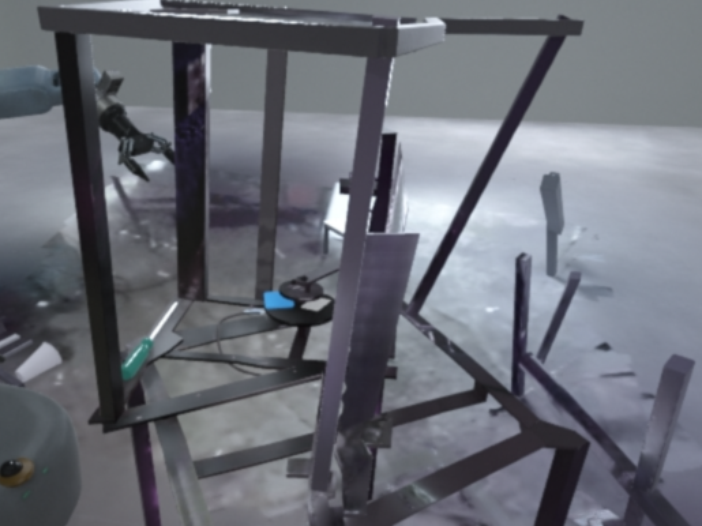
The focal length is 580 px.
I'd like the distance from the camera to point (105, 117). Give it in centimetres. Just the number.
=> 121.7
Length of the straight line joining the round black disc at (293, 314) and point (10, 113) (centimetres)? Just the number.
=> 82.9
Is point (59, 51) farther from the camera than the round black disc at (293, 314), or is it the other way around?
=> round black disc at (293, 314)
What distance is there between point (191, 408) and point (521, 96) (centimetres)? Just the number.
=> 64.6
